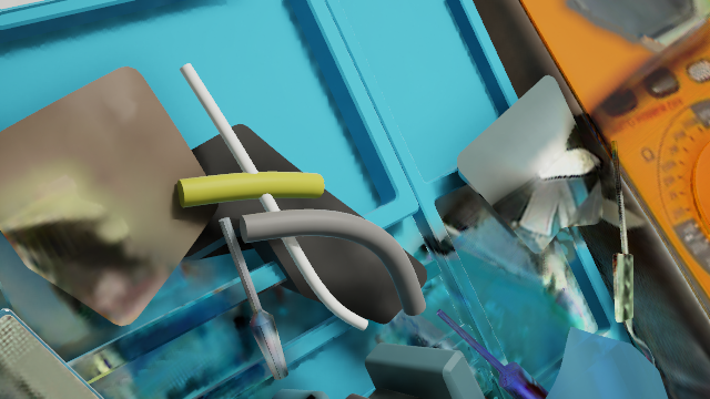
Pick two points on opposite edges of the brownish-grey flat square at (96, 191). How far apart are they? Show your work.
True span: about 3.7 cm
Edges: (43, 108), (159, 288)
Span in the image = sqrt((159 - 43)^2 + (288 - 108)^2) = 214 px
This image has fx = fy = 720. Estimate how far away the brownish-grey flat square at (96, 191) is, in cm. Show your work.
Depth = focal length * true span / span in the image = 720 * 3.7 / 214 = 12.4 cm
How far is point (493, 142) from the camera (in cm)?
18.9
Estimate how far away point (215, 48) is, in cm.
16.8
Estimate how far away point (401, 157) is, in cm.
18.4
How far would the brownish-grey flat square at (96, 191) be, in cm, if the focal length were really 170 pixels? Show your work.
Depth = focal length * true span / span in the image = 170 * 3.7 / 214 = 2.9 cm
